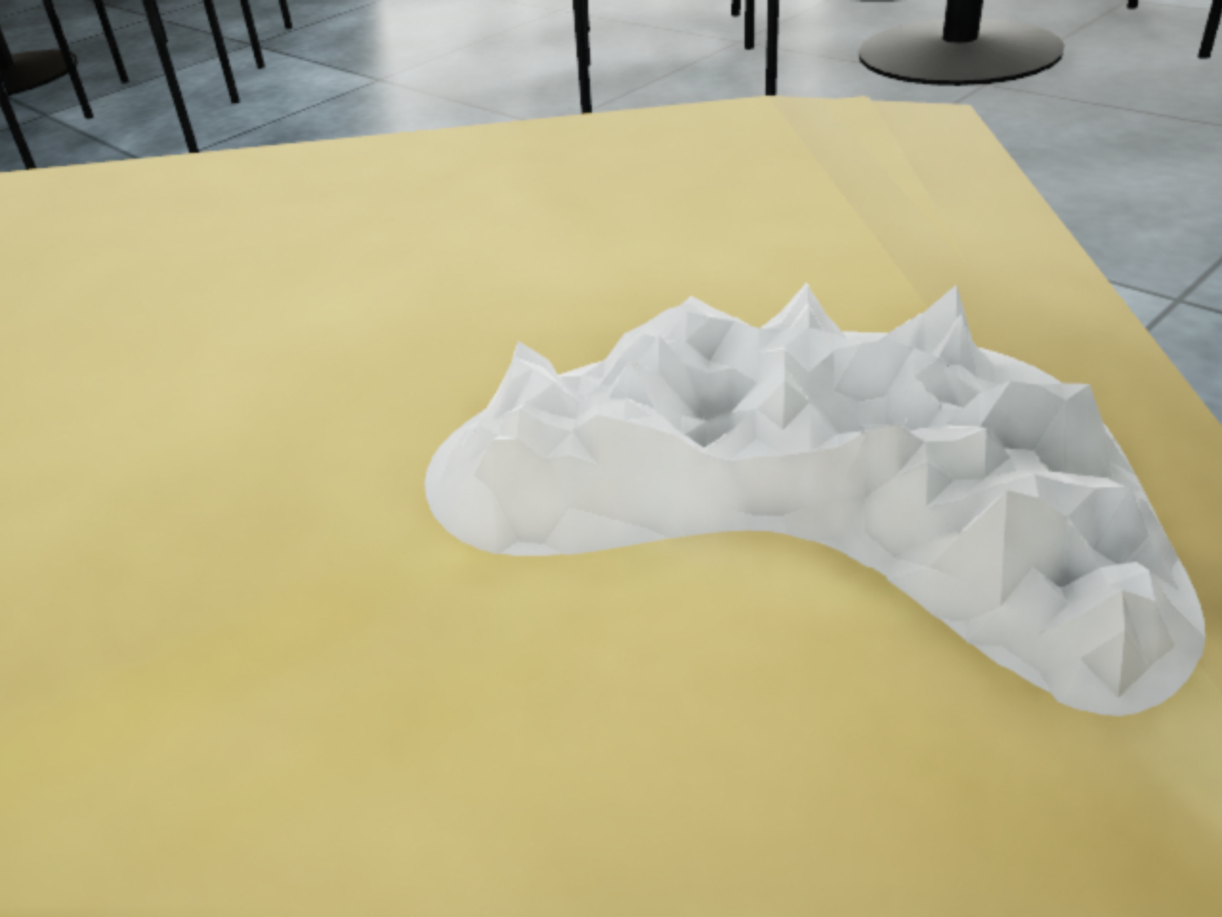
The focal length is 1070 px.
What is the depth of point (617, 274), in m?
0.41
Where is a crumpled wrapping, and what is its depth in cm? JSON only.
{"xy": [946, 495], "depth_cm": 26.9}
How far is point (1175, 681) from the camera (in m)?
0.23
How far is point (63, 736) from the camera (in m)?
0.26
